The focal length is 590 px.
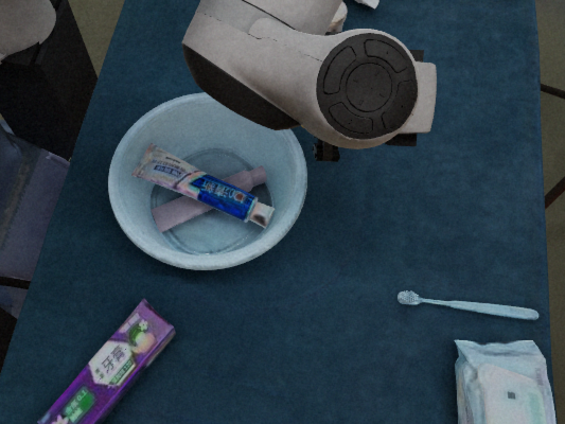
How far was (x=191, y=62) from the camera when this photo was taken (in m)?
0.433

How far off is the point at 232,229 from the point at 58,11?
504 mm

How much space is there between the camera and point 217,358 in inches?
29.50

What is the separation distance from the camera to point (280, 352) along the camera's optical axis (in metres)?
0.757

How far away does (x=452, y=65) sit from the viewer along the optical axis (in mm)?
964

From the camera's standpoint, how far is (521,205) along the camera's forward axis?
86.2 cm

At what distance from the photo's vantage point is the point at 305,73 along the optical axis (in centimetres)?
39.0

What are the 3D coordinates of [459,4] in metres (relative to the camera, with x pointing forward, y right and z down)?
(1.020, 0.303, -0.355)

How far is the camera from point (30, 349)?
743 mm

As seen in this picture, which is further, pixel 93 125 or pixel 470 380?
pixel 93 125

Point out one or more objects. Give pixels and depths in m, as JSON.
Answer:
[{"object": "toothbrush", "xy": [413, 298], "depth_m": 0.783}, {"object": "purple toothpaste box", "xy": [121, 371], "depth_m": 0.699}, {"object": "tube", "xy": [180, 213], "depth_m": 0.811}]

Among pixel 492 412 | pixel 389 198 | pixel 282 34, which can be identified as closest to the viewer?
pixel 282 34

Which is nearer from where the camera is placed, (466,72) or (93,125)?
(93,125)

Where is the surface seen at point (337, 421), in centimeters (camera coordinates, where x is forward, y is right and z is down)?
(72.5, 6.7, 25.7)

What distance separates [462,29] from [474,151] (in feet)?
0.778

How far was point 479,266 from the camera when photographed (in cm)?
81.9

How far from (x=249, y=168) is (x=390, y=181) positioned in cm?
20.8

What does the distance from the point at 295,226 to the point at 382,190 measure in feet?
0.461
